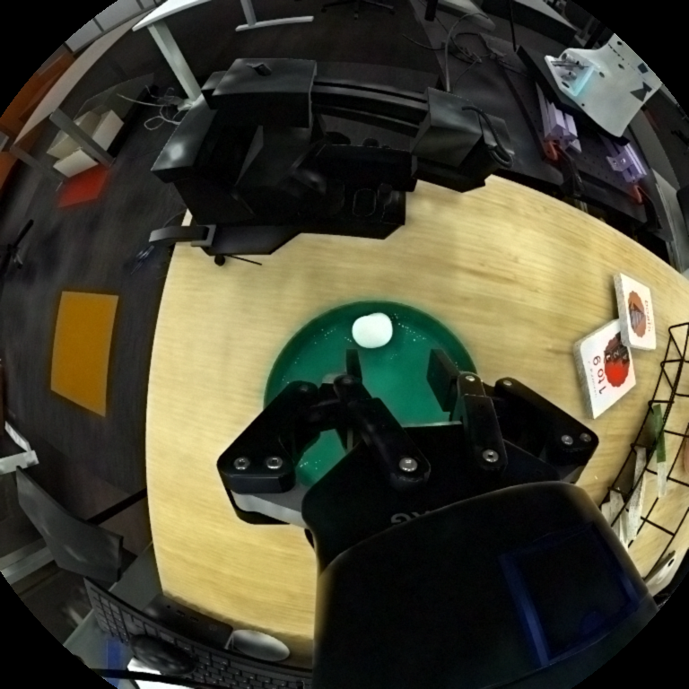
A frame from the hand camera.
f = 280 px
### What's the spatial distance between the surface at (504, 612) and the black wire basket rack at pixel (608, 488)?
A string stretched from the surface at (504, 612) to the black wire basket rack at pixel (608, 488) would measure 40.3 cm.

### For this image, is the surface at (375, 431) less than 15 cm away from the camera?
Yes.

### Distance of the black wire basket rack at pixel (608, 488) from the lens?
The black wire basket rack at pixel (608, 488) lies at roughly 21.6 cm from the camera.

